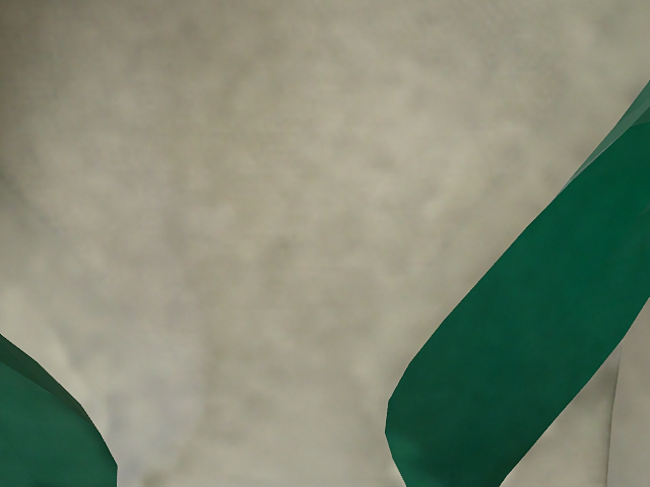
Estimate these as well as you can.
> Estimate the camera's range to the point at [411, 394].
Around 6.5 centimetres
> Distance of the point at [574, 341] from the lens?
Around 6.7 centimetres
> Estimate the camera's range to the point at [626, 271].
Around 6.6 centimetres
